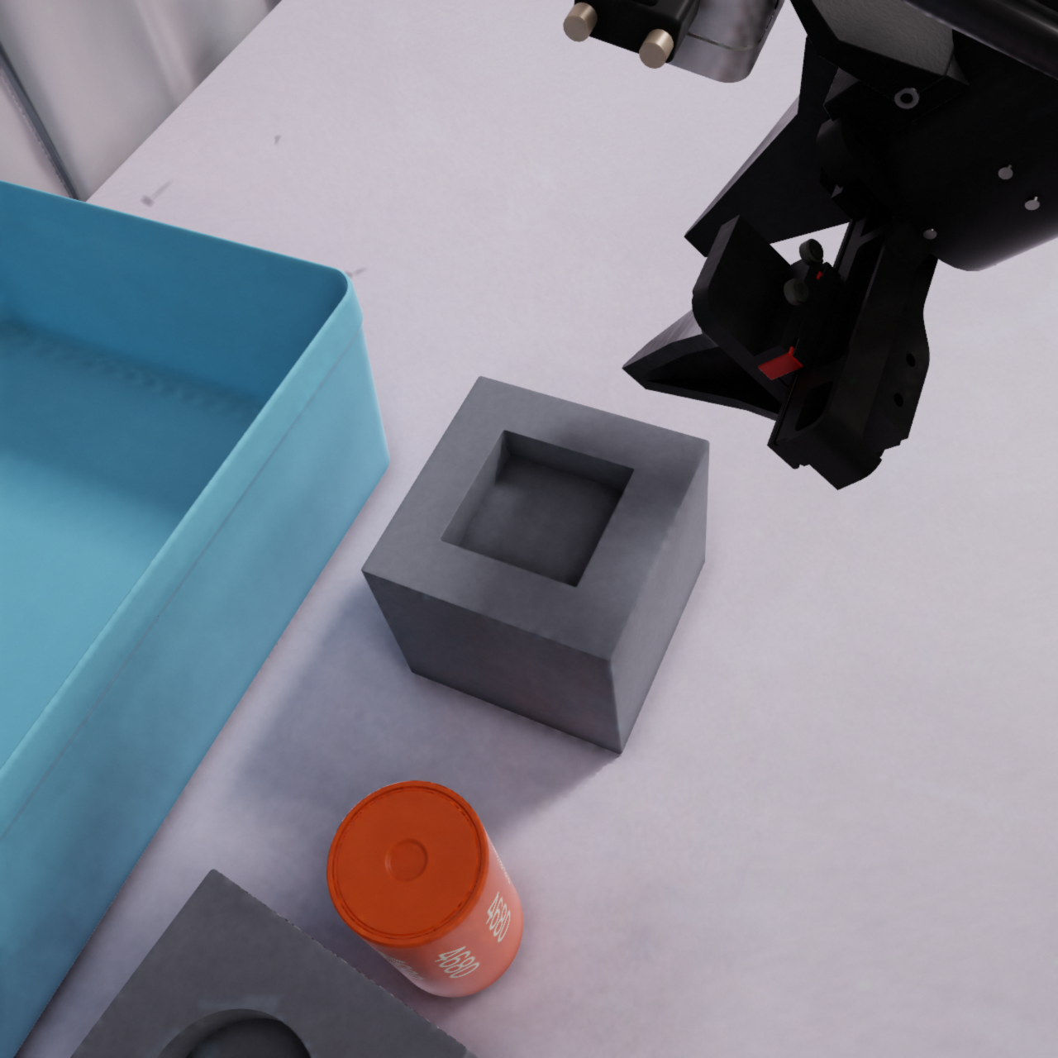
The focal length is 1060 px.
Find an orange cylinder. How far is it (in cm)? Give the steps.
Location: (437, 916)
Edge pixels: (351, 929), (498, 854)
Apparent span = sqrt((498 - 351)^2 + (929 - 854)^2) = 165 px
Actual span: about 4.6 cm
Depth = focal length * actual span / apparent span = 1060 * 4.6 / 165 = 29.6 cm
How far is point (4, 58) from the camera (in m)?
0.54
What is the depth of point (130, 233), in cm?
43.6
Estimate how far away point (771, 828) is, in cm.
36.9
